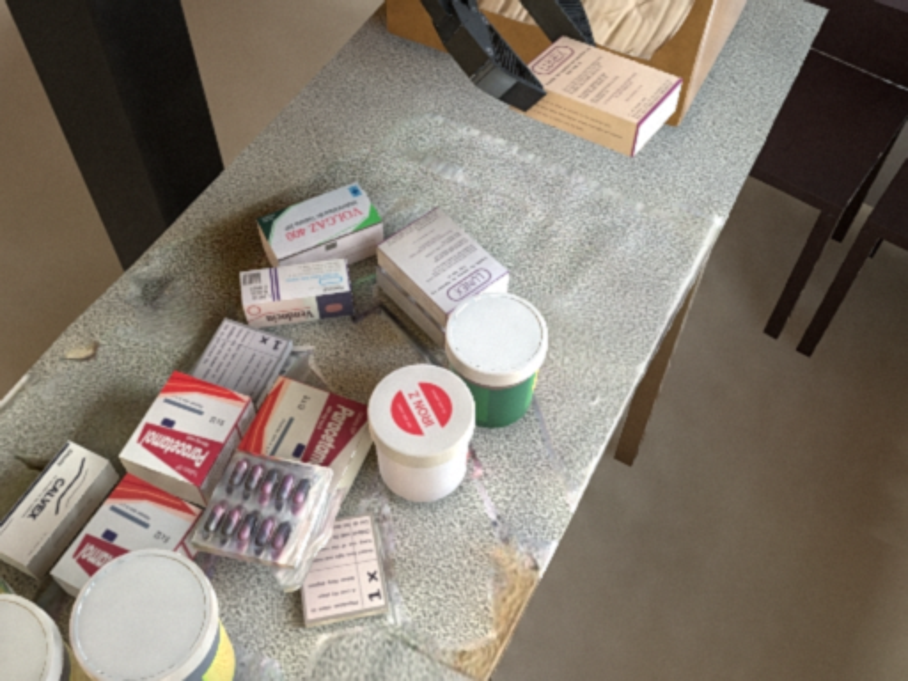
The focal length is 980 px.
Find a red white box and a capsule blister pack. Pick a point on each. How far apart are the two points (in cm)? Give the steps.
Red white box: at (289, 415), depth: about 80.0 cm
Capsule blister pack: at (259, 524), depth: about 73.7 cm
Offset across the image: about 7.8 cm
Depth offset = 80.0 - 73.7 = 6.3 cm
Straight-line distance = sqrt(offset across the image^2 + depth offset^2) = sqrt(7.8^2 + 6.3^2) = 10.0 cm
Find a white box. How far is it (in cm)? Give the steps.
Location: (84, 474)
Edges: (10, 563), (95, 454)
Size in pixels = sqrt((95 - 10)^2 + (563 - 454)^2) = 138 px
Actual size: about 10.2 cm
Distance = focal length * actual size / size in pixels = 980 * 10.2 / 138 = 72.4 cm
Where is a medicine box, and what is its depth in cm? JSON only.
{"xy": [579, 75], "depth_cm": 69.7}
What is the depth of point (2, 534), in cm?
74.6
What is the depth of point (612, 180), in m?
1.001
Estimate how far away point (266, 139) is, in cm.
102.9
